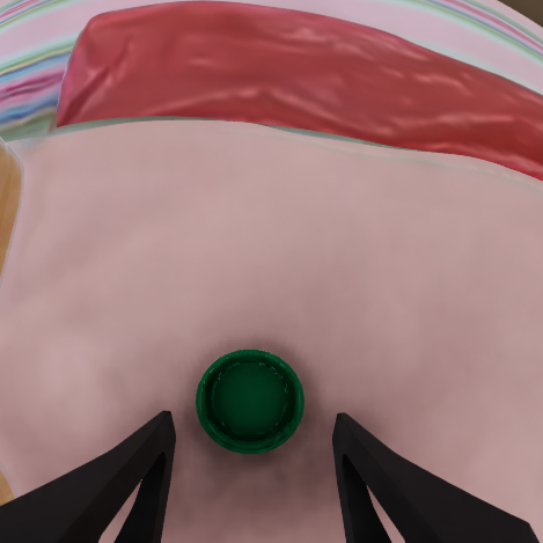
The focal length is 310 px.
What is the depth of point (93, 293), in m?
0.122
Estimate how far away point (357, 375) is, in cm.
12.5
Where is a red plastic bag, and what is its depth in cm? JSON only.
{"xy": [394, 107], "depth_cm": 13.7}
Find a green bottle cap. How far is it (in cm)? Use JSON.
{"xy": [239, 400], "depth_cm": 11.9}
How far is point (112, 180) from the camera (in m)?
0.129
